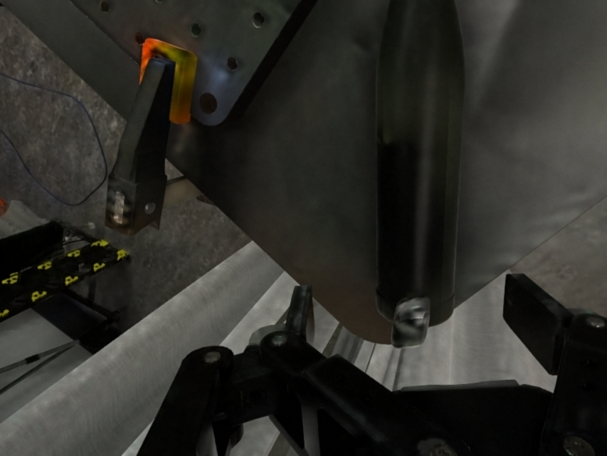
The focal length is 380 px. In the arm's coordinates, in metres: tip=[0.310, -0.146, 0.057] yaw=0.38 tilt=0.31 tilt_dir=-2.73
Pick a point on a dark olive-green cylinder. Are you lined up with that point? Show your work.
Dark olive-green cylinder: at (432, 177)
Going straight down, the gripper lands at: (404, 280)
Offset right in the picture ≈ 0.011 m
Offset up in the picture ≈ 0.049 m
Picture right, in the arm's axes = (cos(yaw), sin(yaw)) = (cos(0.38), sin(0.38)) = (0.929, 0.371)
Picture up, in the arm's axes = (-sin(yaw), cos(yaw)) = (-0.371, 0.929)
Move = offset right × picture right + offset up × picture up = 0.011 × (0.929, 0.371) + 0.049 × (-0.371, 0.929) = (-0.008, 0.050) m
Target = tip + move = (0.310, -0.146) + (-0.008, 0.050) = (0.302, -0.096) m
Length of the move = √((-0.008)² + 0.050²) = 0.051 m
Lined up (within 0.02 m)? 0.051 ≥ 0.02, so no
